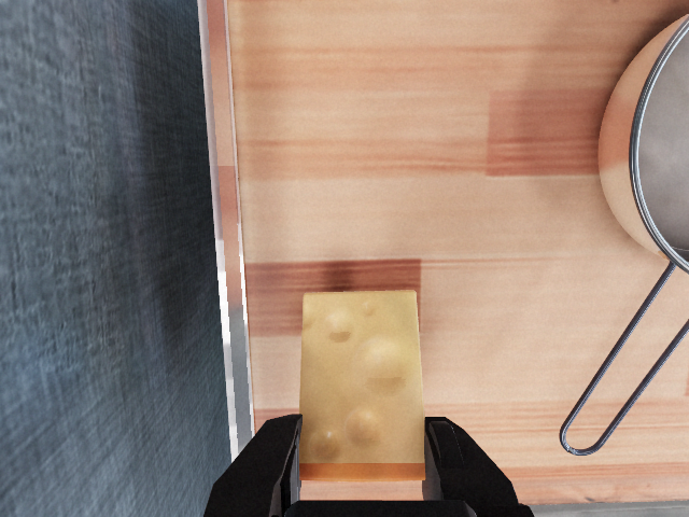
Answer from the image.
- fingers-to-silver metal saucepan @ x=657, y=105 vertical offset, tool frame (centimeters; positive means down): -10.6
- the silver metal saucepan @ x=657, y=105 lateral offset from jaws (centimeters; positive means right): 10.6
